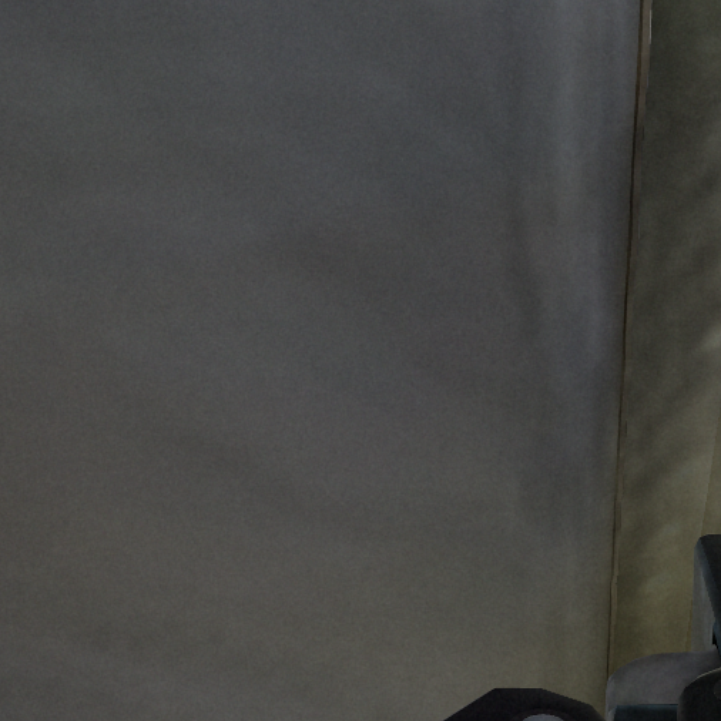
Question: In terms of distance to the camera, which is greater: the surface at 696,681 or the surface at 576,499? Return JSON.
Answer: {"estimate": "surface at 576,499"}

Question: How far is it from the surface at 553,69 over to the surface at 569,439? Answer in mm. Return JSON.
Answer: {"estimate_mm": 54}

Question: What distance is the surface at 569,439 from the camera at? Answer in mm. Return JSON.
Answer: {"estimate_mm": 159}

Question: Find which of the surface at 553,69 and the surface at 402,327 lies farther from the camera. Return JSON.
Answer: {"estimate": "surface at 402,327"}

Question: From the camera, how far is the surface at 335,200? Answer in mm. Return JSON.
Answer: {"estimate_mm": 134}

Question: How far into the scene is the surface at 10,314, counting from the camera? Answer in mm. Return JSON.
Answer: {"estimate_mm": 160}

